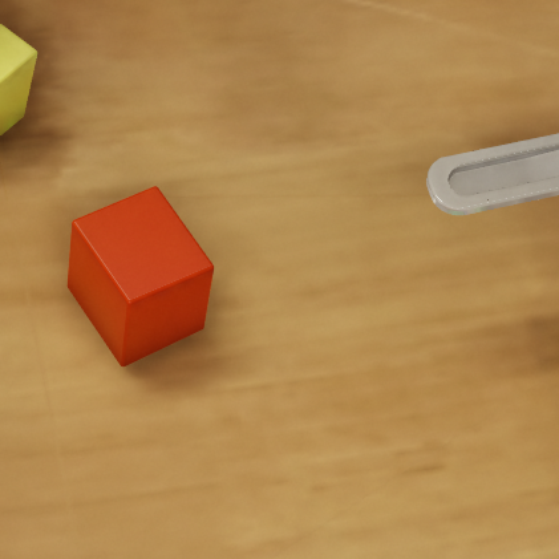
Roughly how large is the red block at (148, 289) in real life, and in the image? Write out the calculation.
Real size ≈ 4.5 cm
Edges: (97, 211), (181, 338)
Size in the image = √((181 − 97)² + (338 − 211)²) = 152 px
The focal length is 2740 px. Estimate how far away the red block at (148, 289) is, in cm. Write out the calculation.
Distance = focal length × real size ÷ size in the image = 2740 × 4.5 ÷ 152 = 81.1 cm
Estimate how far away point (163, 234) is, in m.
0.772
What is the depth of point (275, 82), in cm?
85.1
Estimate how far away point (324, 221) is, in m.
0.824
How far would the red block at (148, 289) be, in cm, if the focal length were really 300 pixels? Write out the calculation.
Distance = focal length × real size ÷ size in the image = 300 × 4.5 ÷ 152 = 8.9 cm
